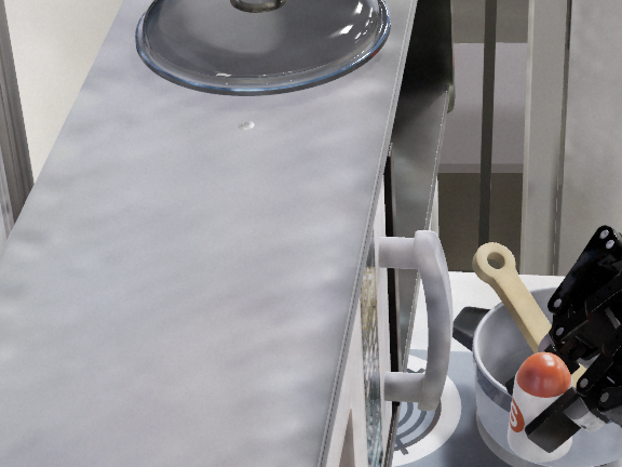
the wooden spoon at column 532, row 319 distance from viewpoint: 110.0 cm.
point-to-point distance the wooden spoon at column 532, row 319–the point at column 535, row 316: 0.3 cm.
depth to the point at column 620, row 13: 141.8 cm.
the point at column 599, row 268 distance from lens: 93.5 cm.
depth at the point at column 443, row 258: 73.5 cm.
